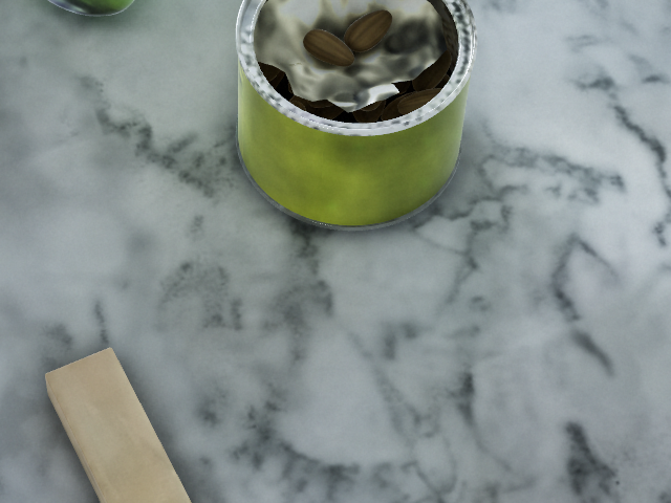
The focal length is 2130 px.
Query: The wooden block @ (87, 387) — depth?
Result: 713 mm
Query: Looking at this photo, what's the depth of the almond @ (373, 31)?
Result: 762 mm
Query: Taking depth into account, what's the distance between the almond @ (373, 31) and the wooden block @ (87, 387)?
Result: 165 mm
Query: What distance separates the spot at (110, 314) from the camera?
Result: 746 mm
Query: What distance separates the spot at (231, 256) from the camera?
Result: 761 mm
Query: Can you measure the spot at (667, 151) to the spot at (670, 176)?
Result: 11 mm
